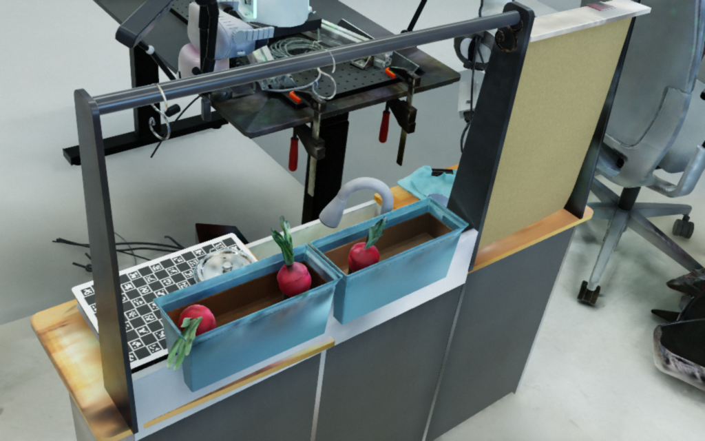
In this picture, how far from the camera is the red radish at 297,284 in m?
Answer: Looking through the camera, the red radish at 297,284 is about 1.14 m away.
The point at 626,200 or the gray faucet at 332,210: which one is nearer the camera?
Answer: The point at 626,200 and the gray faucet at 332,210 differ in depth, and the closer of them is the gray faucet at 332,210.
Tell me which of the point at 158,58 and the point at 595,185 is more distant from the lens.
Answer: For the point at 158,58 versus the point at 595,185, the deeper object is the point at 595,185.
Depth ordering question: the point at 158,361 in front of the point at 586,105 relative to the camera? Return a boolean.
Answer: true
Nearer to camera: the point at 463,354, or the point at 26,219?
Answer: Of the two, the point at 463,354 and the point at 26,219, the one nearest the camera is the point at 463,354.
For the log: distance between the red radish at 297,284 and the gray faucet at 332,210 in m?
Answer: The direct distance between the red radish at 297,284 and the gray faucet at 332,210 works out to 0.20 m.
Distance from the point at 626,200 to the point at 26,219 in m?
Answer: From the point at 26,219 to the point at 626,200 it is 1.86 m.
